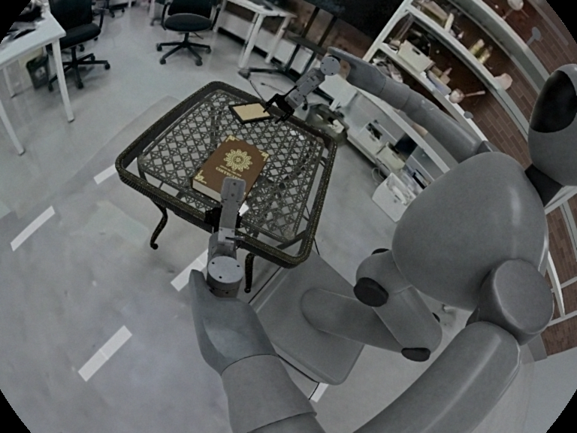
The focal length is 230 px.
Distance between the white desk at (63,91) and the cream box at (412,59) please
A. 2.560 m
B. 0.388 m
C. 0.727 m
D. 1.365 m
A
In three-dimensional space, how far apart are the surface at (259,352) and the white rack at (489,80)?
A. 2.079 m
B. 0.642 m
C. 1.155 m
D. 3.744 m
A
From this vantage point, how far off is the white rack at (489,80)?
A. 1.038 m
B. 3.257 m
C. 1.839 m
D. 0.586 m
A
